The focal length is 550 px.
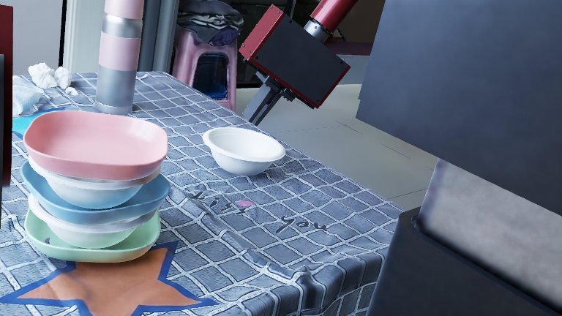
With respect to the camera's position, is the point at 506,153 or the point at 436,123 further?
the point at 436,123

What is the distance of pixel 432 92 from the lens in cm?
25.4

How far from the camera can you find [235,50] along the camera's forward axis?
8.461ft

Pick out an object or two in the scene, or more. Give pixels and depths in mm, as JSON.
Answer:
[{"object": "bottle", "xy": [110, 97], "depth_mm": 1005}, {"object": "white tissue paper", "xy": [64, 80], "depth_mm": 1074}, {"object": "white bowl", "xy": [240, 151], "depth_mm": 955}, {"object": "pink square plate", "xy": [64, 155], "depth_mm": 590}]

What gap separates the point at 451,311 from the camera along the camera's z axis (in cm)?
32.6

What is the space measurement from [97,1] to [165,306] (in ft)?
5.949

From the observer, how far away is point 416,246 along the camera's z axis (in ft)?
1.106

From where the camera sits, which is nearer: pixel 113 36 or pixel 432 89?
pixel 432 89

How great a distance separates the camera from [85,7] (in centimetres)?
207.8

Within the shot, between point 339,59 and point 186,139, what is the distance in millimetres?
322

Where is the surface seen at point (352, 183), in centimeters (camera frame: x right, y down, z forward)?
(12.1, 4.4, 93.1)

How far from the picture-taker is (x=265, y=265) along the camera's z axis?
649mm

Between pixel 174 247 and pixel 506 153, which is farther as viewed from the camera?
pixel 174 247

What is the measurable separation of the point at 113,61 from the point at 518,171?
868mm

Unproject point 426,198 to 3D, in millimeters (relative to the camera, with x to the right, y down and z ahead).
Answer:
(91, 26, 344)

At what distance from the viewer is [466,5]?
0.237 meters

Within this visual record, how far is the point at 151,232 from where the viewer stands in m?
0.655

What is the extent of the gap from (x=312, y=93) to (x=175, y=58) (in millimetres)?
1735
